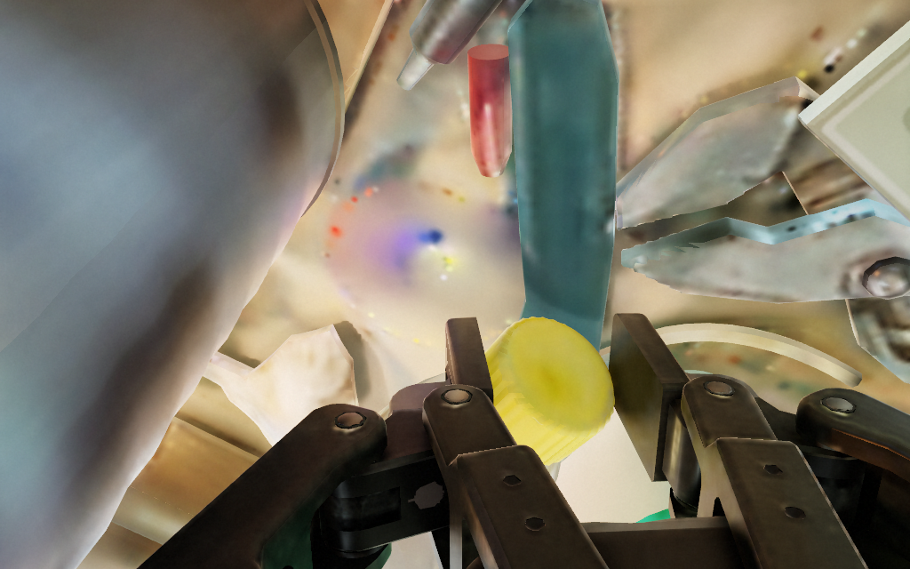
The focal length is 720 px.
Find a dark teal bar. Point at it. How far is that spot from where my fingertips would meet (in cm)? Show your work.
Where the fingertips would meet: pixel (542, 351), depth ≈ 17.0 cm
Dark teal bar: pixel (575, 134), depth ≈ 16.2 cm
Ahead = object depth − fingertip depth = 16.2 − 17.0 = -0.8 cm
Right of the fingertips ≈ 0.7 cm
Down from the fingertips ≈ -5.0 cm
Distance = √(ahead² + right² + down²) = √((-0.8)² + 0.7² + (-5.0)²) = 5.1 cm
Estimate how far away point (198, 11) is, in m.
0.116
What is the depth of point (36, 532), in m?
0.080
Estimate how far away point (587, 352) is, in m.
0.171
